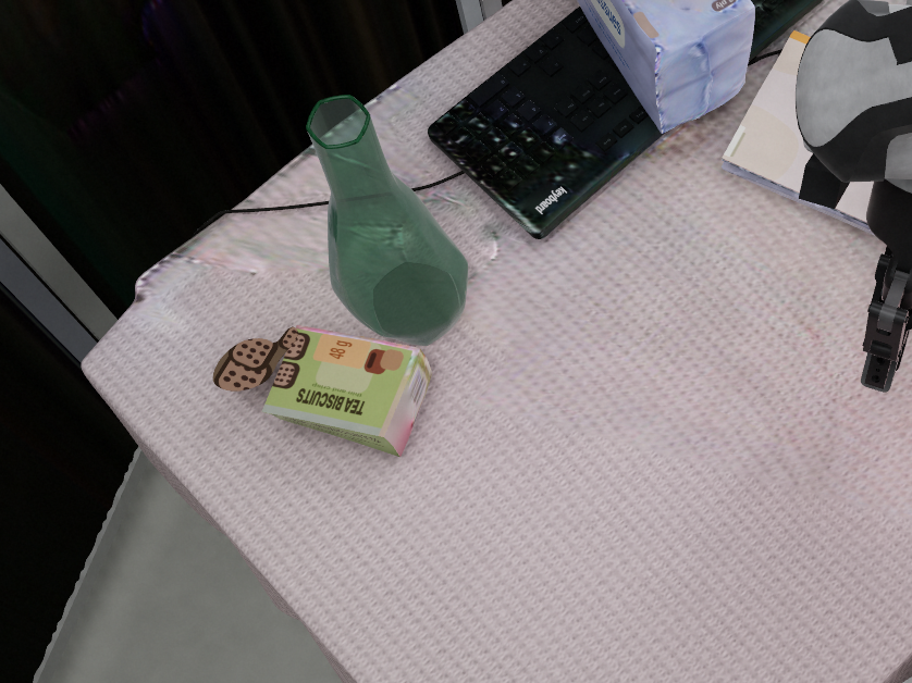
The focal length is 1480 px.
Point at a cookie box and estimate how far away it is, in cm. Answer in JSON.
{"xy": [387, 389], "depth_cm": 111.9}
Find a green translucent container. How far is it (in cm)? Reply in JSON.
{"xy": [403, 258], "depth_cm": 105.8}
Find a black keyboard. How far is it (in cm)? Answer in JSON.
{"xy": [530, 126], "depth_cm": 124.3}
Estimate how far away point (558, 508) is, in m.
1.131
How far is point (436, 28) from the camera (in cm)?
176.5
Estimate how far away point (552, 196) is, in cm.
121.5
